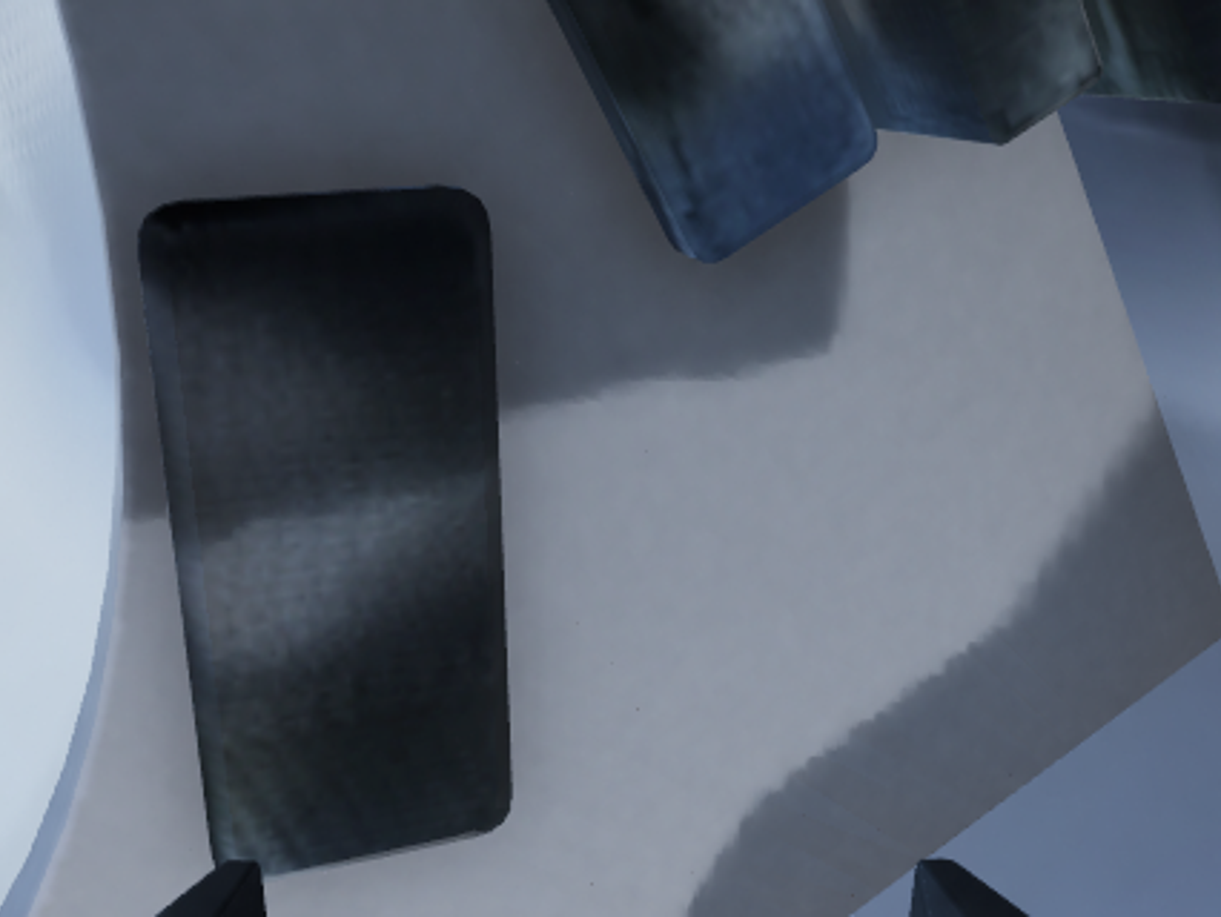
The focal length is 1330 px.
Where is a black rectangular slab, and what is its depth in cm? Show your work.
Position in the image: (371, 709)
Opposite edges: (311, 192), (352, 864)
Size in pixels = sqrt((352 - 311)^2 + (864 - 192)^2) = 673 px
True size ≈ 9.0 cm
Depth = focal length * true size / size in pixels = 1330 * 9.0 / 673 = 17.8 cm
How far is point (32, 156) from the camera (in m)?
0.198
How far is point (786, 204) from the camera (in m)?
0.171
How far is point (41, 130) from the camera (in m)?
0.192
